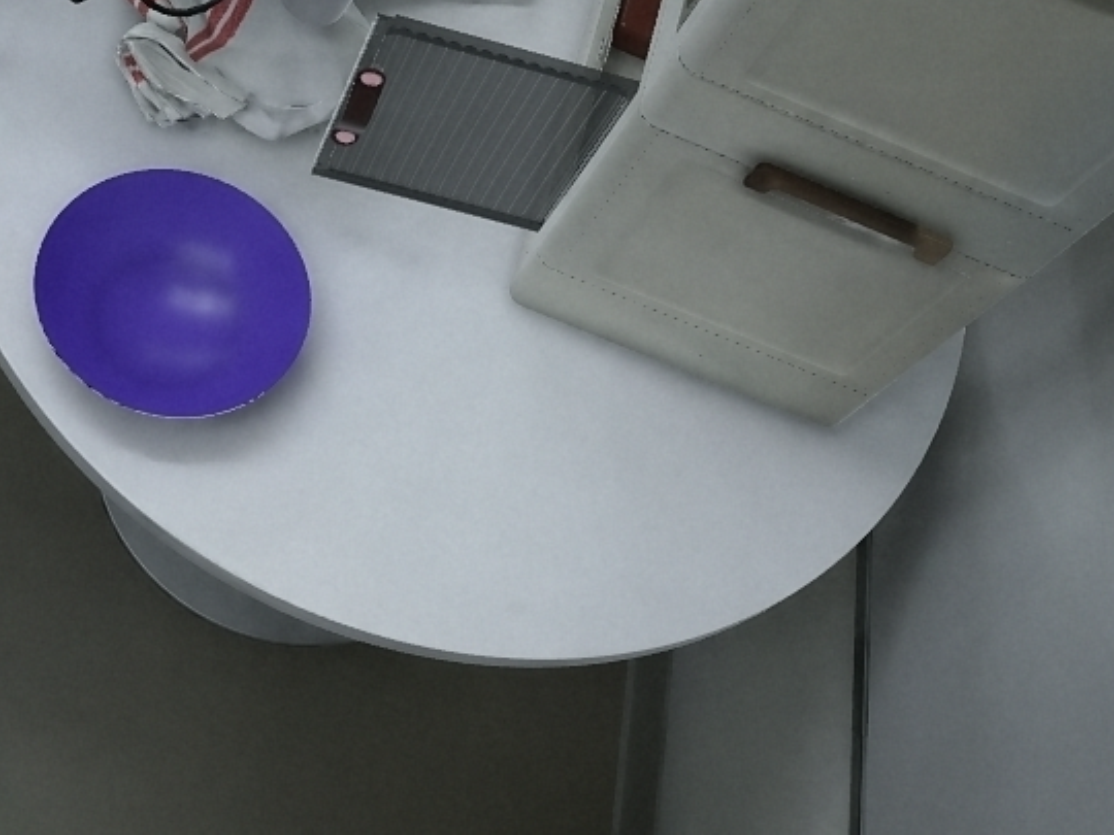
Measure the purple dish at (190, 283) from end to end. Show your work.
Physical size ≈ 20.1 cm
Opposite edges: (33, 293), (311, 293)
Size in pixels = 311 − 33 = 278 px
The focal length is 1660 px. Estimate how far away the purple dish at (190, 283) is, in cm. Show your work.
Distance from the camera = focal length × physical size / size in pixels = 1660 × 20.1 / 278 = 120.0 cm
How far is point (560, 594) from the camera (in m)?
1.232
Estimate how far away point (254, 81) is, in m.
1.297
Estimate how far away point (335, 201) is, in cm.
132.4
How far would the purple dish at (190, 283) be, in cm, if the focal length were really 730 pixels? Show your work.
Distance from the camera = focal length × physical size / size in pixels = 730 × 20.1 / 278 = 52.8 cm
